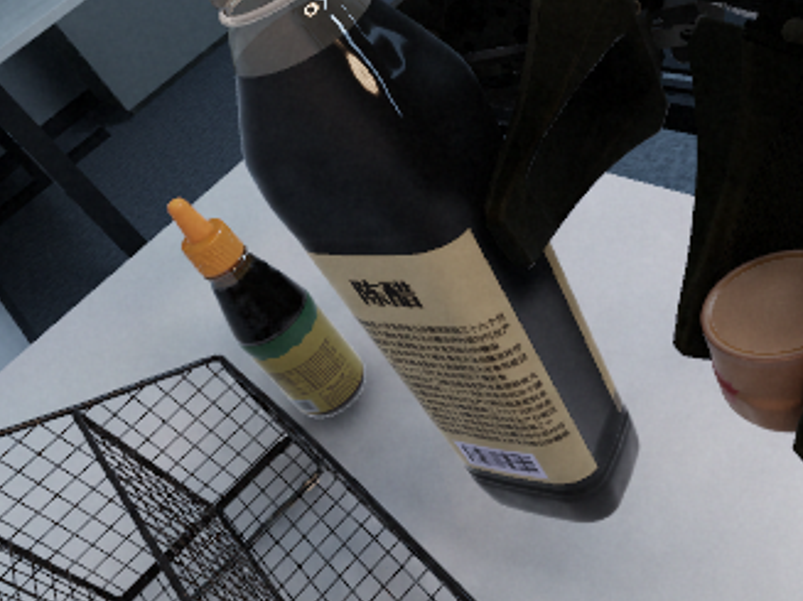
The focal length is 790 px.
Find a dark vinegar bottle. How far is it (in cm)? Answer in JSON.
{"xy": [536, 437], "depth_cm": 26.2}
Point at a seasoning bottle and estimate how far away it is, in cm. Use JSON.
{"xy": [325, 388], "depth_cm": 52.6}
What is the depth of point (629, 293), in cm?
50.9
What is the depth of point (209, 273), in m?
0.46
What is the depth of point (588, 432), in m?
0.28
